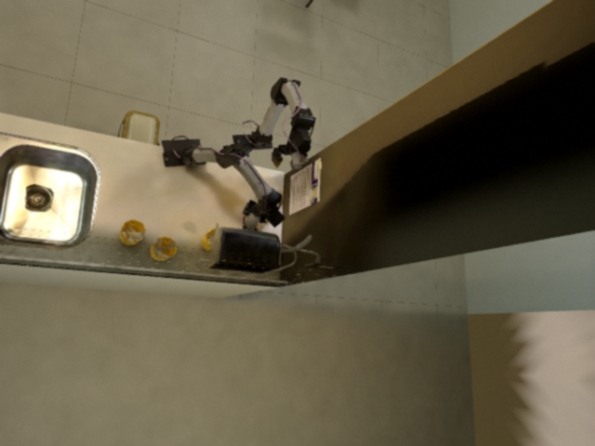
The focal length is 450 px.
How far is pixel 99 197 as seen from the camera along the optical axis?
1.928 metres

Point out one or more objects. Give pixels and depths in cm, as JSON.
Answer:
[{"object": "pale grey cable", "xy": [303, 242], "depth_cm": 180.9}, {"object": "black appliance", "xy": [244, 245], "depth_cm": 162.8}]

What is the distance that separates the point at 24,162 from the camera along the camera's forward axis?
194.7 centimetres

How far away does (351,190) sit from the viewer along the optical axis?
1.790 m

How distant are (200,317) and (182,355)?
0.254 m

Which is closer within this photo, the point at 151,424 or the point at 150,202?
the point at 150,202

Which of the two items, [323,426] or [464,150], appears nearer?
[464,150]

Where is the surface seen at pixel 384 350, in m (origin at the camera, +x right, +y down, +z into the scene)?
(0.678, 0.998, 3.542)

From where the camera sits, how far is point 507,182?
1157 mm

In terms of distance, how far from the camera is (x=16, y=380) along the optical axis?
2394 millimetres

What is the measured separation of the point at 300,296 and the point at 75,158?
1840 mm

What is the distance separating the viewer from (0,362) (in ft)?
7.800

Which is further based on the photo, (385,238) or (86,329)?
(86,329)

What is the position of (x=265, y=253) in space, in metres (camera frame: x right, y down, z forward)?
(-0.117, 0.111, 1.661)

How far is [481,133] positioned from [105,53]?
2.608m

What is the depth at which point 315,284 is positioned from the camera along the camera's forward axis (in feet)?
11.052

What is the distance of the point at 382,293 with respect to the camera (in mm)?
3645

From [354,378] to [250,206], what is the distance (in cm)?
193.6
